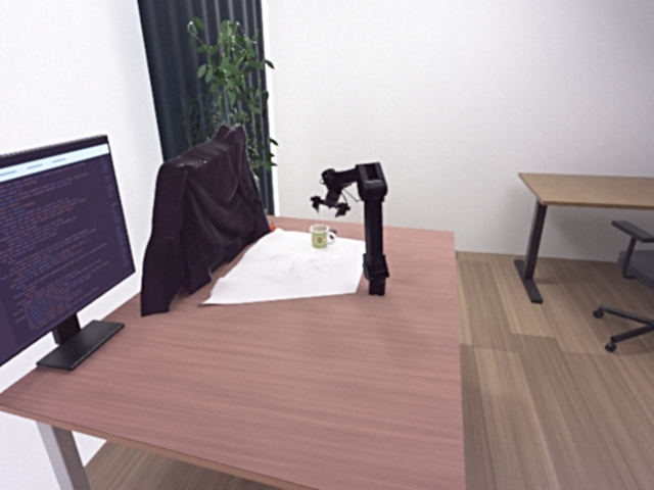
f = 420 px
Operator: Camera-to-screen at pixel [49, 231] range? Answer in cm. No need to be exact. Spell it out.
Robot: One hundred eight centimetres.
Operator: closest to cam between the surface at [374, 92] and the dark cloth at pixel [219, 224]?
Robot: The dark cloth at pixel [219, 224].
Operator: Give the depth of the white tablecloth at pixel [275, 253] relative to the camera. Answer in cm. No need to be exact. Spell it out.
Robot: One hundred seventy-six centimetres.
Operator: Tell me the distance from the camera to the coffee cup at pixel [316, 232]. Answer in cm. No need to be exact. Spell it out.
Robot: One hundred eighty-one centimetres.
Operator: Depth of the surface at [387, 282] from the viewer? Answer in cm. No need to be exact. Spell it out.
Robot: One hundred fifty-six centimetres.
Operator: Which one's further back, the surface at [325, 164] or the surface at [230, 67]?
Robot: The surface at [325, 164].
